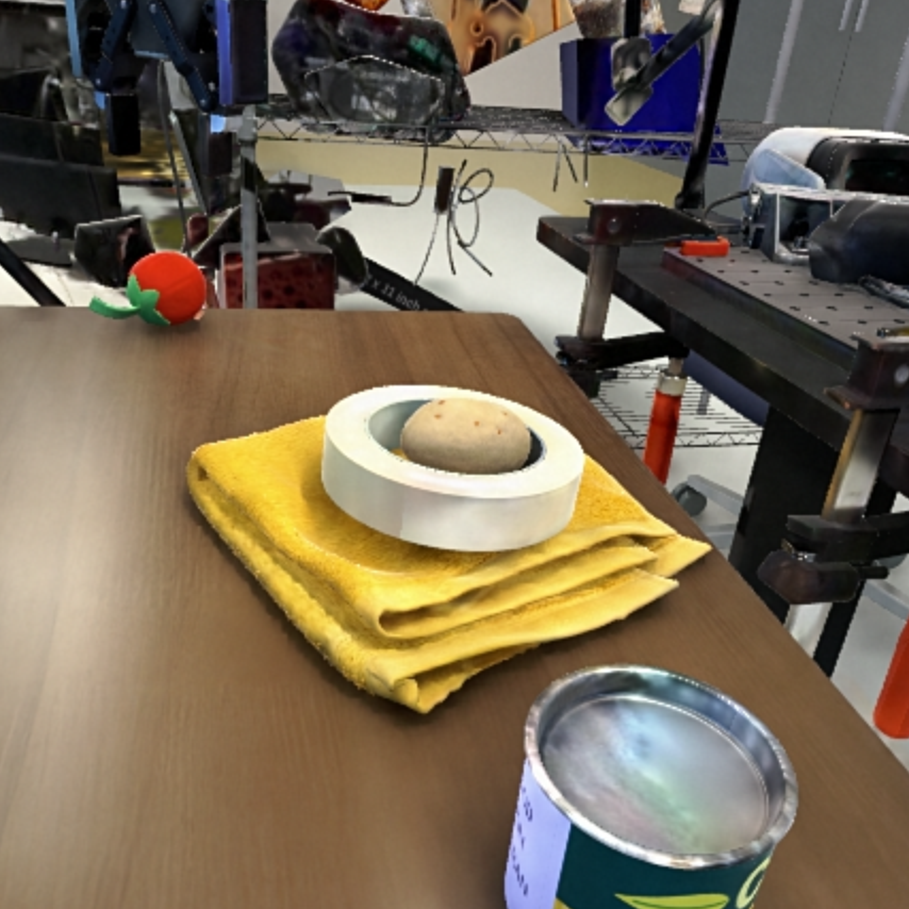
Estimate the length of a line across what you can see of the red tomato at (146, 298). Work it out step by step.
True size ≈ 4.5 cm
Edge pixels: (146, 255), (146, 323)
Size in the image = 323 - 255 = 68 px
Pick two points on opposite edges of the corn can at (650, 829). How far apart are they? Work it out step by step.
True size ≈ 6.1 cm
Edge pixels: (517, 812), (774, 845)
Size in the image = √((774 - 517)² + (845 - 812)²) = 259 px
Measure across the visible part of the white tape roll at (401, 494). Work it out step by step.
True size ≈ 10.5 cm
Edge pixels: (323, 443), (576, 493)
Size in the image = √((576 - 323)² + (493 - 443)²) = 258 px
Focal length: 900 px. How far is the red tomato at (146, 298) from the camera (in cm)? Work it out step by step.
Distance = focal length × true size / size in the image = 900 × 4.5 / 68 = 59.6 cm
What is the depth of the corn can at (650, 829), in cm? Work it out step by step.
Distance = focal length × true size / size in the image = 900 × 6.1 / 259 = 21.2 cm
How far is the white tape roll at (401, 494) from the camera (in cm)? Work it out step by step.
Distance = focal length × true size / size in the image = 900 × 10.5 / 258 = 36.6 cm
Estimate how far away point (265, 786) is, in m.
0.275
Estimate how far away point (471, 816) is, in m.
0.271
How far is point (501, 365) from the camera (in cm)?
60.9
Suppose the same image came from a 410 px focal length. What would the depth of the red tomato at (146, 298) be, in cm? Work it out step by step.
Distance = focal length × true size / size in the image = 410 × 4.5 / 68 = 27.1 cm
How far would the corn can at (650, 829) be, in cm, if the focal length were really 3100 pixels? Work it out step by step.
Distance = focal length × true size / size in the image = 3100 × 6.1 / 259 = 73.0 cm
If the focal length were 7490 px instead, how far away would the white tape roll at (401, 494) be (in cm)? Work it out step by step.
Distance = focal length × true size / size in the image = 7490 × 10.5 / 258 = 304.8 cm
